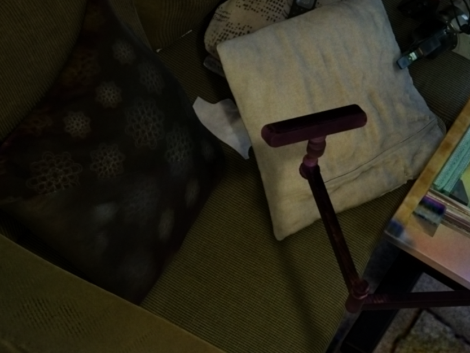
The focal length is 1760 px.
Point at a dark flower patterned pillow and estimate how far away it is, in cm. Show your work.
Location: (135, 182)
Edges: (56, 250), (167, 67)
Span in pixels = √((167 − 56)² + (250 − 67)²) = 214 px
Physical span ≈ 42.9 cm
Depth = focal length × physical span / span in pixels = 1760 × 42.9 / 214 = 352.8 cm
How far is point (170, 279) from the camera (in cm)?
344.3
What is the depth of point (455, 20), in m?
3.711
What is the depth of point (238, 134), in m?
3.643
